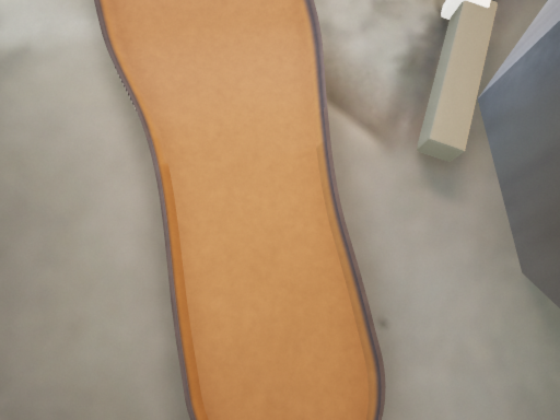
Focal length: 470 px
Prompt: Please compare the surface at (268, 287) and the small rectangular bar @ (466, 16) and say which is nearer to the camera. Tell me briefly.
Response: That's the surface at (268, 287).

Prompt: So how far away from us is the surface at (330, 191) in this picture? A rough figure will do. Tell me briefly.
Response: Estimated at 6 inches.

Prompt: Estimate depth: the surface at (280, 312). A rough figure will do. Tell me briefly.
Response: Around 6 inches.

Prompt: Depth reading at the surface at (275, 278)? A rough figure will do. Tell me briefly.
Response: 6 inches.

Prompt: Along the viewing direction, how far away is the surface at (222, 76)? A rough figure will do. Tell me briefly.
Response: Roughly 7 inches.

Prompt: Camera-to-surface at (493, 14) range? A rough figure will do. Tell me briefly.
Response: About 7 inches from the camera.

